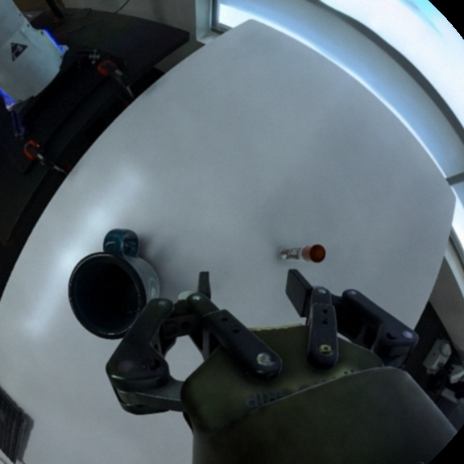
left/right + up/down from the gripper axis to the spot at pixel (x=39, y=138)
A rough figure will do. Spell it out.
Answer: Thirty-five centimetres to the left, eighteen centimetres up.
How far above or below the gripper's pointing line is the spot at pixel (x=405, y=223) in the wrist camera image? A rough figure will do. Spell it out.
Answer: Two centimetres up.
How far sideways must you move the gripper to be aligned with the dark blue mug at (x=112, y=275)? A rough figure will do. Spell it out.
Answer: Seventeen centimetres to the left.
